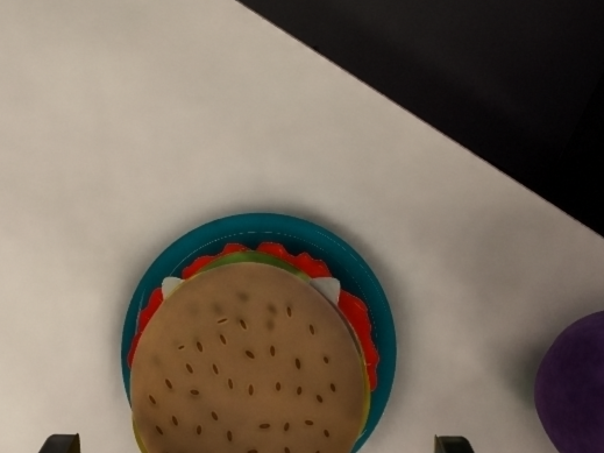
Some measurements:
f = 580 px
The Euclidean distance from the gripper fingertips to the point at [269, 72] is 14 cm.
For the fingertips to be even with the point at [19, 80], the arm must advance 10 cm.
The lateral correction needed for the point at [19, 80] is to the left.
